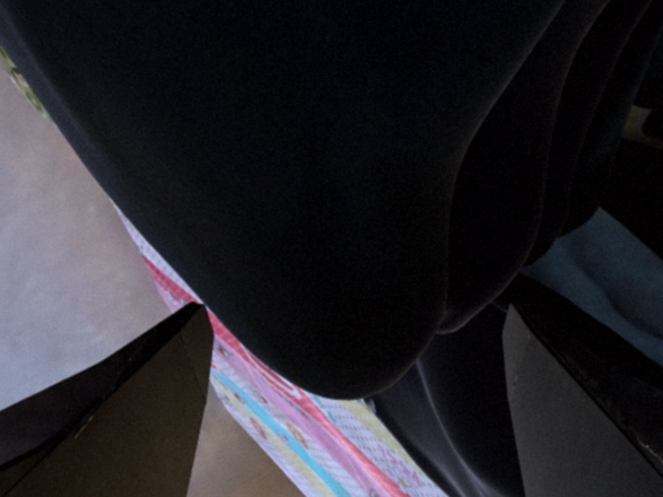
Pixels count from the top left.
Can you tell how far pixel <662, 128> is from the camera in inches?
14.5 inches
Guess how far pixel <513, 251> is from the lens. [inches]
6.8 inches
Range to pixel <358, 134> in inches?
4.7 inches
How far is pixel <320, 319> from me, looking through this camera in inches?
6.5 inches
